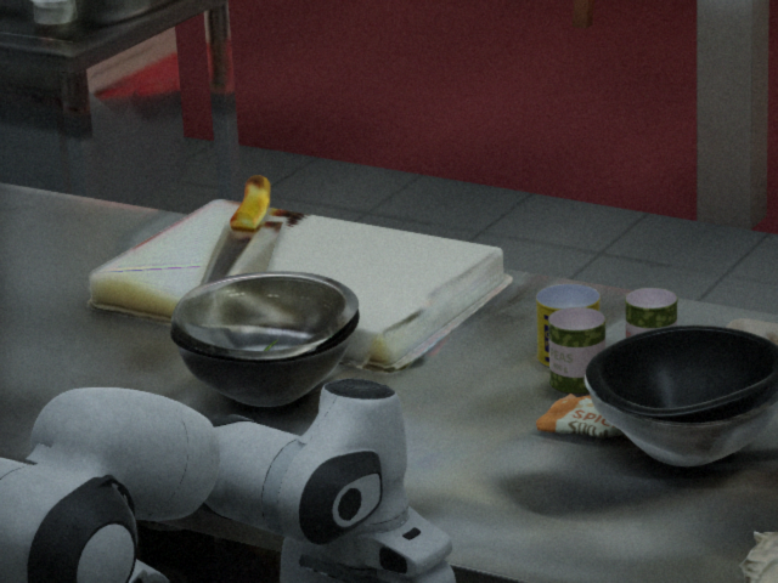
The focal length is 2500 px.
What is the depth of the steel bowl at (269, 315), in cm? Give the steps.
Real size ~ 22.4 cm
Opposite edges: (171, 315), (353, 315)
Size in pixels = 353 - 171 = 182 px
Distance from the camera = focal length * real size / size in pixels = 2500 * 22.4 / 182 = 307.7 cm
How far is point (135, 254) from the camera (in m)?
3.325
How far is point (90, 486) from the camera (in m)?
2.029
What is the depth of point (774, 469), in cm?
278.6
